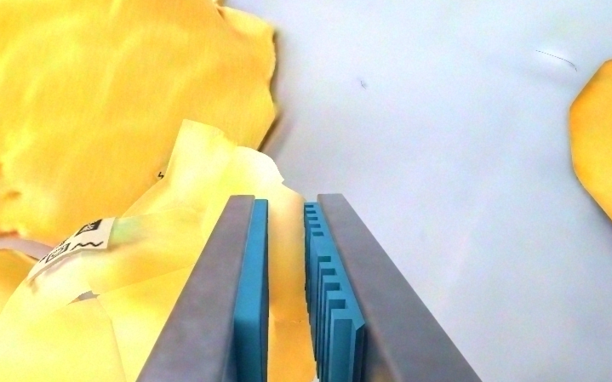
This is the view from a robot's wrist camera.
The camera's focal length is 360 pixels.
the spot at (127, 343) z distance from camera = 9.4 centimetres
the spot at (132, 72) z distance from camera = 23.1 centimetres
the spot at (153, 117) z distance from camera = 24.3 centimetres
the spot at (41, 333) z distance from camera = 9.0 centimetres
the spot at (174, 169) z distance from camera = 22.2 centimetres
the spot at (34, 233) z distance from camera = 26.2 centimetres
